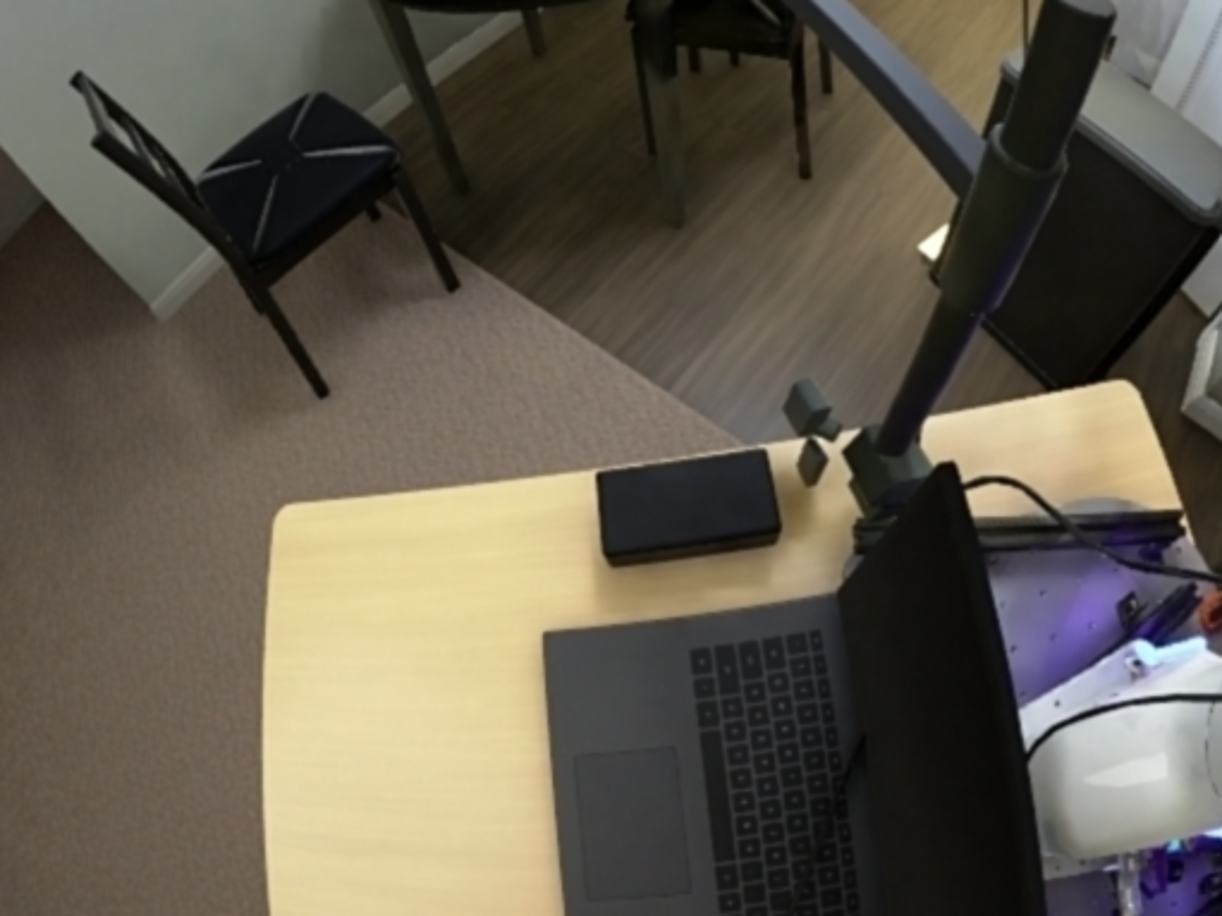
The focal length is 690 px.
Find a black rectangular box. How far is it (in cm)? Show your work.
Pixel: (680, 505)
Opposite edges: (598, 521), (776, 495)
Size in pixels = √((776 - 598)² + (521 - 495)²) = 180 px
Physical size ≈ 14.5 cm
Distance from the camera = focal length × physical size / size in pixels = 690 × 14.5 / 180 = 55.6 cm
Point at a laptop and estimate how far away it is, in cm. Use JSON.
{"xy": [721, 740], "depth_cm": 47.3}
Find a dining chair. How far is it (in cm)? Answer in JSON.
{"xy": [326, 147], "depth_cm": 132.8}
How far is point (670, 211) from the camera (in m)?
1.660
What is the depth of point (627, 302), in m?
1.615
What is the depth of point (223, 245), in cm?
114.1
